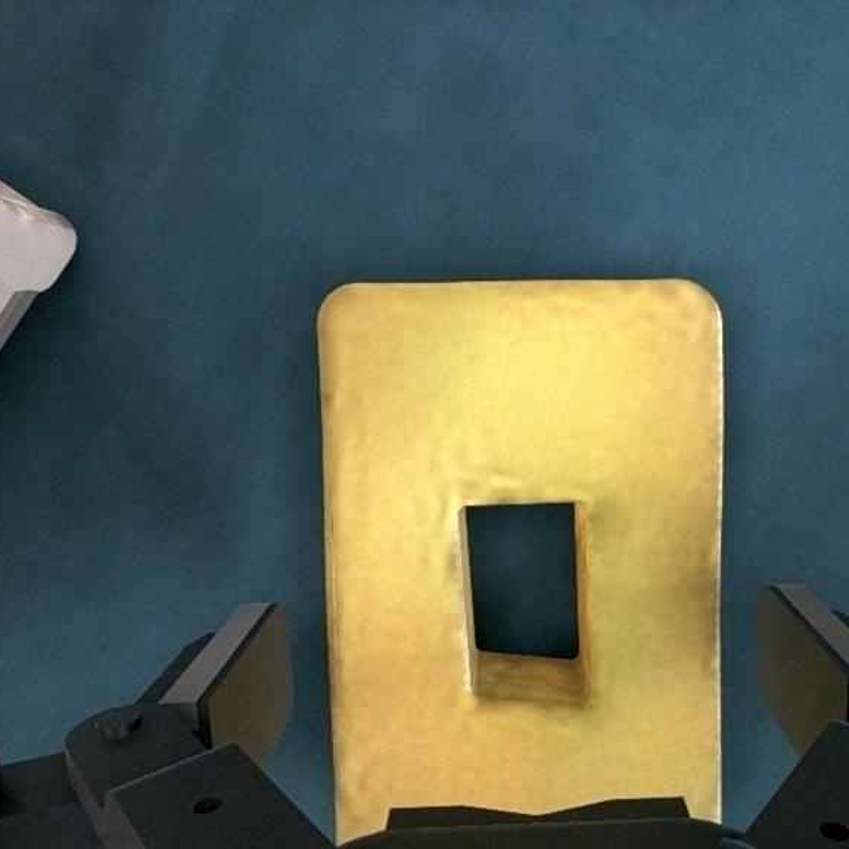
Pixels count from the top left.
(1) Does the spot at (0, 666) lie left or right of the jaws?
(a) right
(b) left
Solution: b
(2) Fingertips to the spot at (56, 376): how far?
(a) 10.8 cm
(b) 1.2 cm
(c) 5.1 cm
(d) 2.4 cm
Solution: a
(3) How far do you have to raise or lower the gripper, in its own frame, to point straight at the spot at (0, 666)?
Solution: 1.5 cm down.
